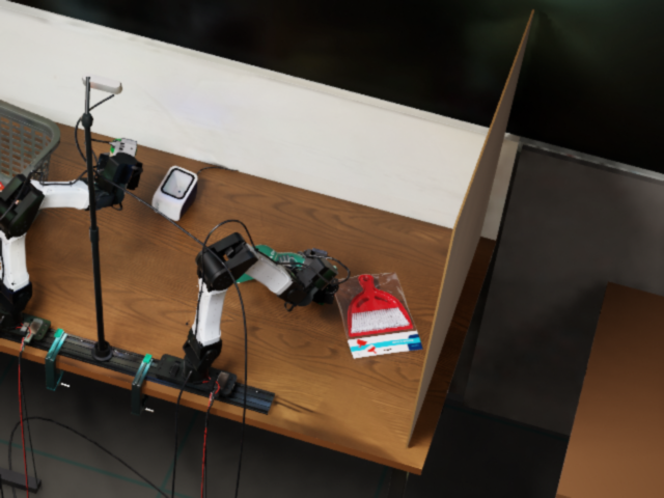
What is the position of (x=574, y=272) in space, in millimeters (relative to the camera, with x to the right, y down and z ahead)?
(676, 65, 4693)

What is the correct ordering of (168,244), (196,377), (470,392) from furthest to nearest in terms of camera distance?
(470,392)
(168,244)
(196,377)

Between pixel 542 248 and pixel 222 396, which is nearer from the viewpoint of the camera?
pixel 222 396

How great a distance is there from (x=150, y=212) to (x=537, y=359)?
123.6 cm

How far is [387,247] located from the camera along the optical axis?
15.222 feet

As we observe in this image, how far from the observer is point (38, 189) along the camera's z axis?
158.12 inches

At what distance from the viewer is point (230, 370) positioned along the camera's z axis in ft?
14.08

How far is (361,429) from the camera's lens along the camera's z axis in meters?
4.20

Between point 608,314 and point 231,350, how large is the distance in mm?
1028

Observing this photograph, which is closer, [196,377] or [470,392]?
[196,377]

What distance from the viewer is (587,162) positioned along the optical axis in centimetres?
442.3

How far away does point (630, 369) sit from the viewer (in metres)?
4.41

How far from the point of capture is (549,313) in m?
4.83

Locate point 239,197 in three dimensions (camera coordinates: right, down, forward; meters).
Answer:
(-0.261, -0.144, 4.722)

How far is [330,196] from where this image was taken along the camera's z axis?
475.7cm

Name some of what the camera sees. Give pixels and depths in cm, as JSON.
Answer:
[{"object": "gray plastic basket", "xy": [9, 113], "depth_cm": 448.9}, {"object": "white barcode scanner", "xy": [181, 186], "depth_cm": 467.0}]

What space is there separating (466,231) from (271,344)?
66.6cm

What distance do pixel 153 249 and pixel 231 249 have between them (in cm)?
63.3
